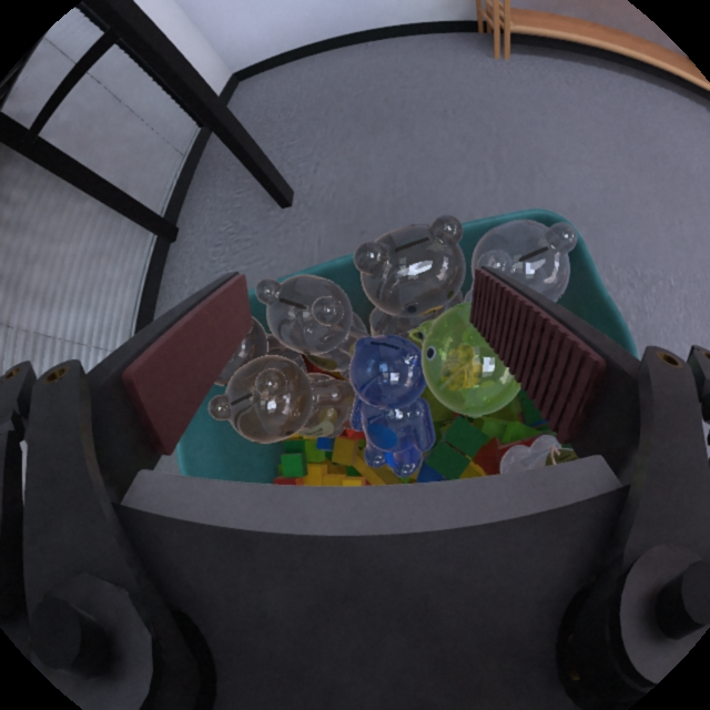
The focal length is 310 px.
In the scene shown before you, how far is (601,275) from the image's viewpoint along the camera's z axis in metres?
0.391

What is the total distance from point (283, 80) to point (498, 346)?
3.764ft

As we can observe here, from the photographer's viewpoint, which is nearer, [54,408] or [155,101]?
[54,408]

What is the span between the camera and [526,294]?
0.248 ft

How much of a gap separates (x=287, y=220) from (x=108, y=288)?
1.443ft

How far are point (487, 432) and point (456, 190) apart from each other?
1.385 feet

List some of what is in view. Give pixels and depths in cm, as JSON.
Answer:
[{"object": "dark blue bear coin bank", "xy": [401, 375], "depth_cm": 23.2}, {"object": "green block", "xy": [295, 463], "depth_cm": 37.8}]

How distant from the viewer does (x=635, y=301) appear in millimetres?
366

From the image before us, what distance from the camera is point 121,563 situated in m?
0.013

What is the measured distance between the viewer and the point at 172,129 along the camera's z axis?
0.611m

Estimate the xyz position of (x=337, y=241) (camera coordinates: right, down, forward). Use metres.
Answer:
(-0.031, -0.207, 0.535)

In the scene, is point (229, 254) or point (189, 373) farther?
point (229, 254)

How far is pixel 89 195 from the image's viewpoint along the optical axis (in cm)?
43.2

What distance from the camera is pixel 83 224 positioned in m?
0.437

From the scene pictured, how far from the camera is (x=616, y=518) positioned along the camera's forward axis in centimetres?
1.8

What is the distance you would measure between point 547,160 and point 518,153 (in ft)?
0.203

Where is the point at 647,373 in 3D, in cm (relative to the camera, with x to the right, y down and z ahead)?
(4.4, 0.3, 3.1)

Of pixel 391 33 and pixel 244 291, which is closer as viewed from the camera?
pixel 244 291
